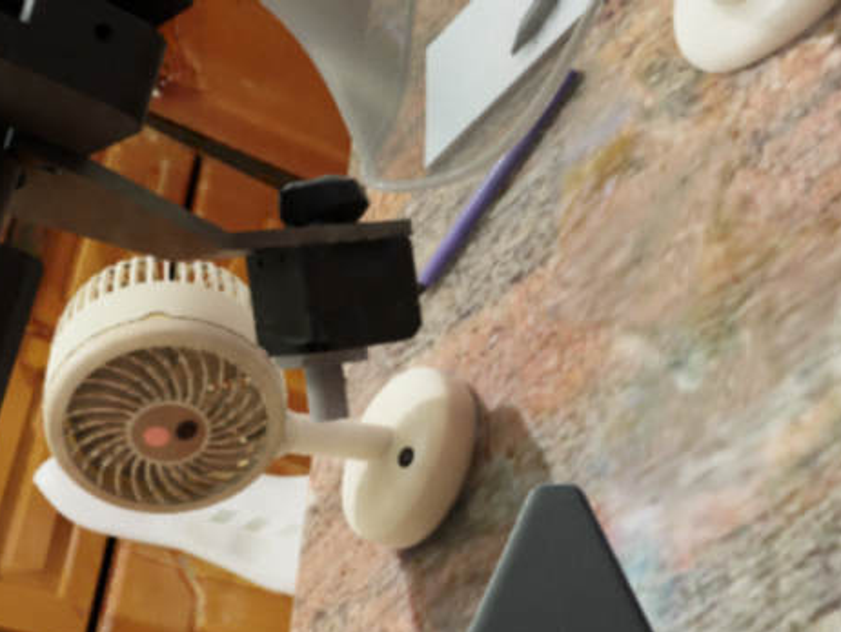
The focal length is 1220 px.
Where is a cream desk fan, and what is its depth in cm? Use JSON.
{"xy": [111, 379], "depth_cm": 41.7}
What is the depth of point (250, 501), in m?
1.64
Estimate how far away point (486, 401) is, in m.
0.51
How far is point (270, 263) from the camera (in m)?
0.23
